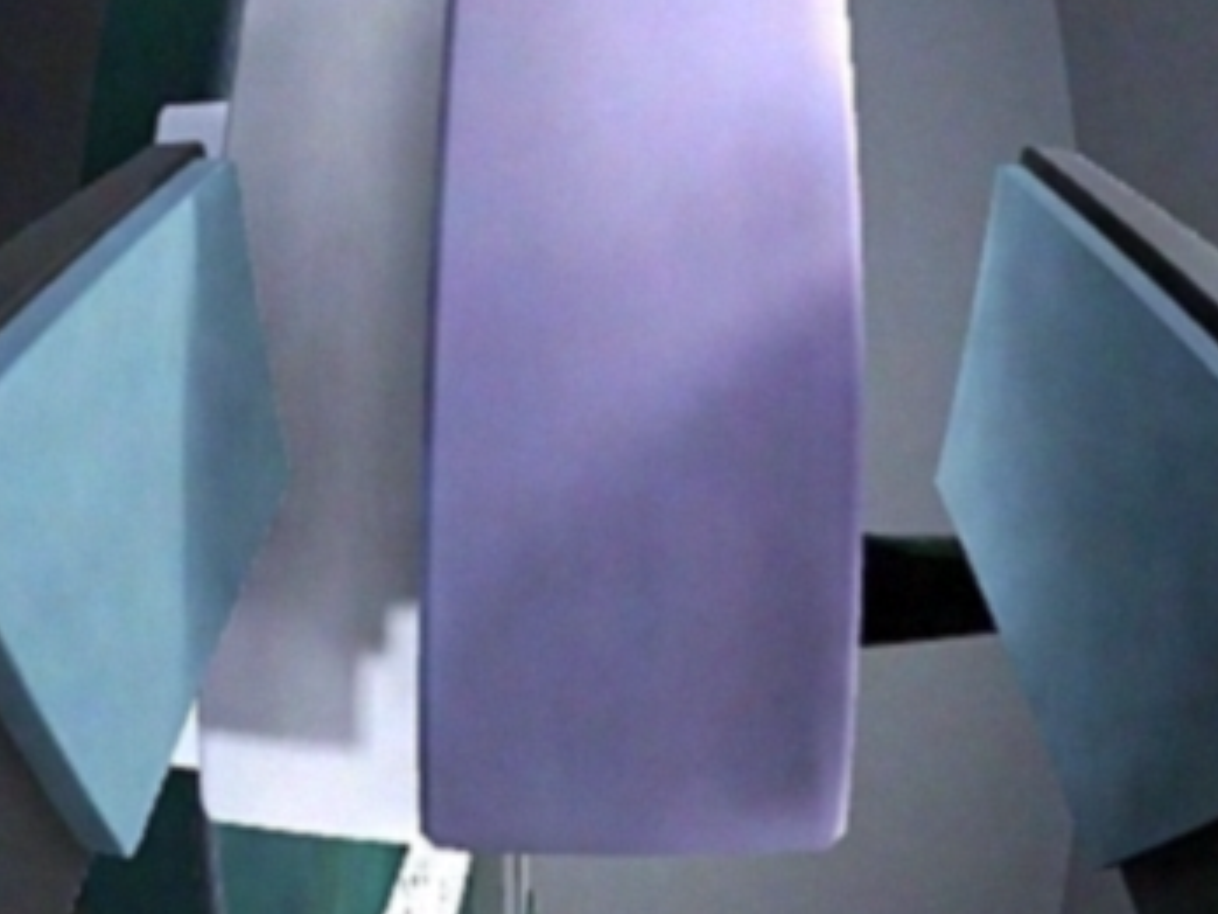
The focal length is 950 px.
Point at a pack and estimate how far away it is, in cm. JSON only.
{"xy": [628, 131], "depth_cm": 6.6}
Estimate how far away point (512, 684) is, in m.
0.061
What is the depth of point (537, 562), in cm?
6.2
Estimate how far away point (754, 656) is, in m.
0.060
